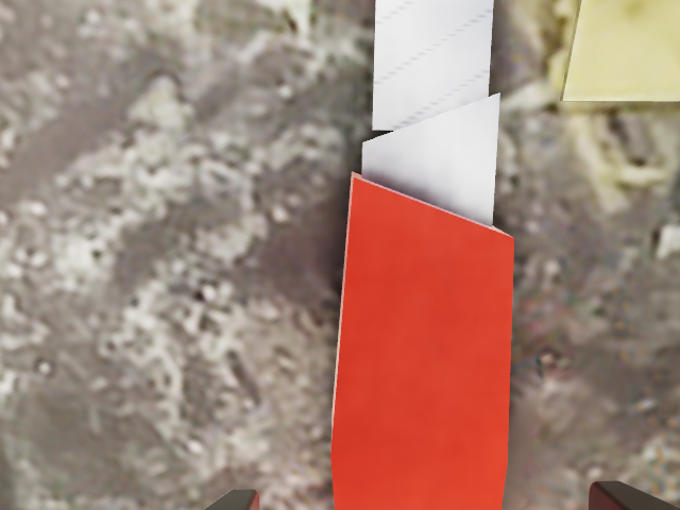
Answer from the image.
Operator: how far between point (405, 224) and the red utility knife at (419, 258)
Robot: Roughly 0.6 centimetres.
Operator: i need the depth for the red utility knife at (419, 258)
Robot: Roughly 10.0 centimetres.
Operator: what is distance of point (422, 106) to the camera
Robot: Roughly 10.5 centimetres.
Operator: Range to point (437, 507)?
Robot: Roughly 10.7 centimetres.
Operator: Could you check if point (458, 179) is closer to the camera than 4.4 centimetres?
Robot: No.
Operator: Where along the depth axis is point (405, 224), counting from the camera?
Robot: Roughly 10.0 centimetres.
Operator: How far is it from point (458, 179) over to point (424, 34)?
Robot: Roughly 2.3 centimetres.
Operator: Depth of point (402, 354) from the viewer?
Robot: Roughly 10.3 centimetres.
